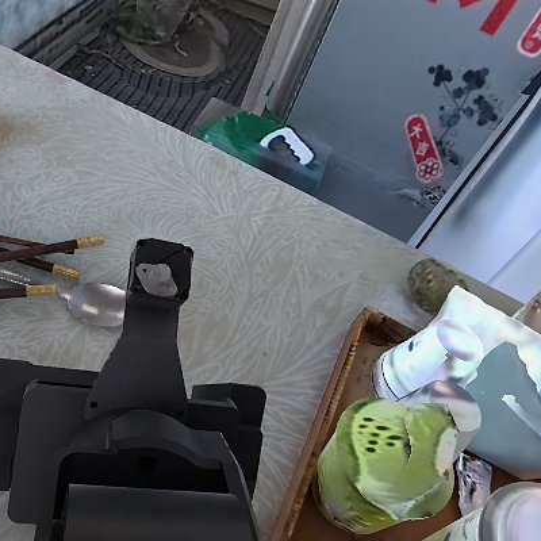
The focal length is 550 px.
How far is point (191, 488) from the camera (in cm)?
21.2
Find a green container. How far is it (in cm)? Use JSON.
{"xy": [367, 475], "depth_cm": 32.6}
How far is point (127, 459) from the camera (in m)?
0.21
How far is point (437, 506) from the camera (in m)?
0.33
